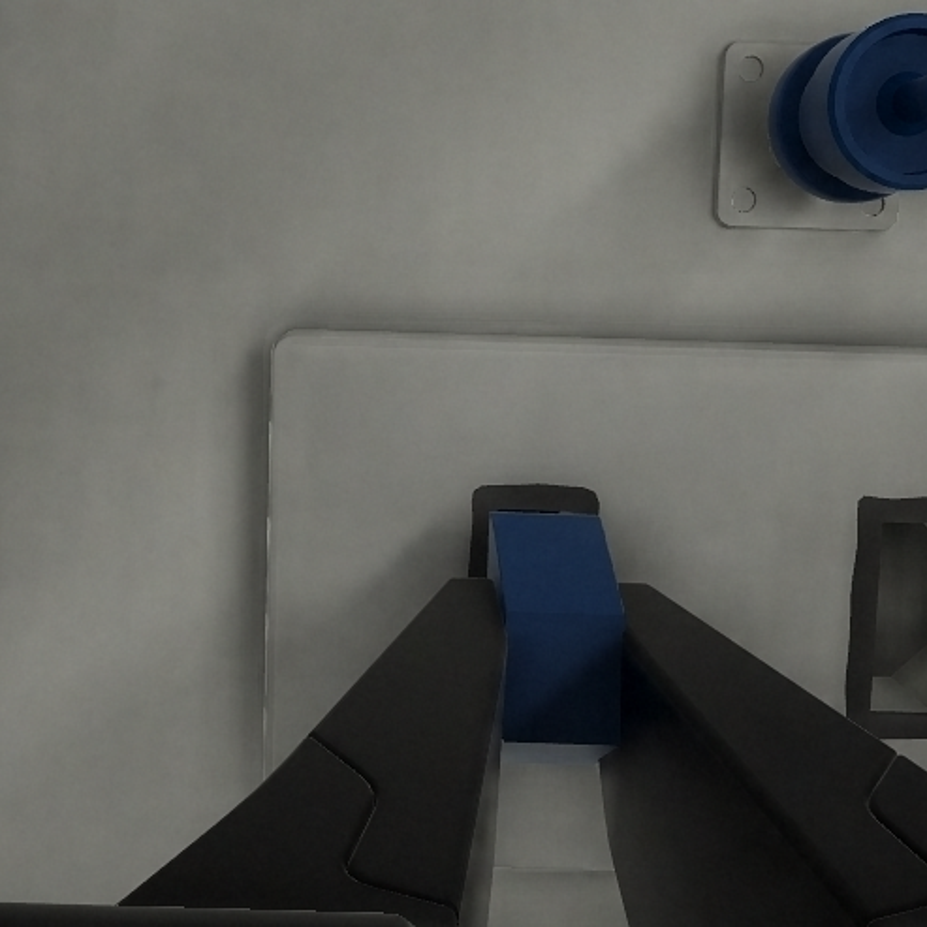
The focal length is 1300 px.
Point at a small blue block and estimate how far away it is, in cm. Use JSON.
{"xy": [551, 724], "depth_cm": 9.6}
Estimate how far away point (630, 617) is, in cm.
9.9
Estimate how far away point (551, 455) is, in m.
0.120
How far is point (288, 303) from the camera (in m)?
0.127
